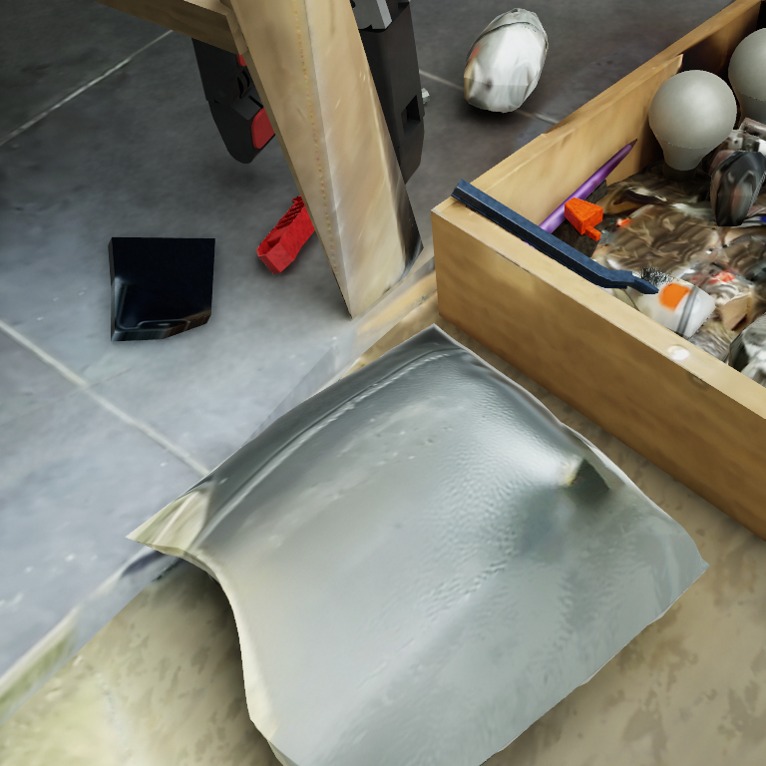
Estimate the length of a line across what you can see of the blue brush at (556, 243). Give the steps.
Actual span ≈ 15.0 cm
Edges: (455, 199), (659, 289)
Span in pixels = sqrt((659 - 455)^2 + (289 - 199)^2) = 223 px
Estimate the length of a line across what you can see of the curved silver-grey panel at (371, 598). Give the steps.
Actual span ≈ 23.1 cm
Edges: (246, 695), (582, 435)
Span in pixels = sqrt((582 - 246)^2 + (695 - 435)^2) = 425 px
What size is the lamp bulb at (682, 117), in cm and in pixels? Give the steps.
Actual span ≈ 5.8 cm
Edges: (654, 94), (716, 146)
Span in pixels = sqrt((716 - 654)^2 + (146 - 94)^2) = 81 px
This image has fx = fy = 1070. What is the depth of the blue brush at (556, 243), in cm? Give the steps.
Depth = focal length * actual span / span in pixels = 1070 * 15.0 / 223 = 72.0 cm
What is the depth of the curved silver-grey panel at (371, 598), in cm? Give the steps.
Depth = focal length * actual span / span in pixels = 1070 * 23.1 / 425 = 58.2 cm
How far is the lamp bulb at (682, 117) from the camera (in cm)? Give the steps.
Depth = focal length * actual span / span in pixels = 1070 * 5.8 / 81 = 76.6 cm
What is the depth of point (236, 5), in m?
0.552
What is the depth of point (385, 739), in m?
0.520
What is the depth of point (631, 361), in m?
0.636
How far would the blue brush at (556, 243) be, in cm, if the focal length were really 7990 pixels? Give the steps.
Depth = focal length * actual span / span in pixels = 7990 * 15.0 / 223 = 537.4 cm
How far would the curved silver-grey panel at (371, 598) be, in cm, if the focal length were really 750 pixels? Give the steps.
Depth = focal length * actual span / span in pixels = 750 * 23.1 / 425 = 40.8 cm
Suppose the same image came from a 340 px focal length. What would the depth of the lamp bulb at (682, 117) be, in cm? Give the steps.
Depth = focal length * actual span / span in pixels = 340 * 5.8 / 81 = 24.3 cm
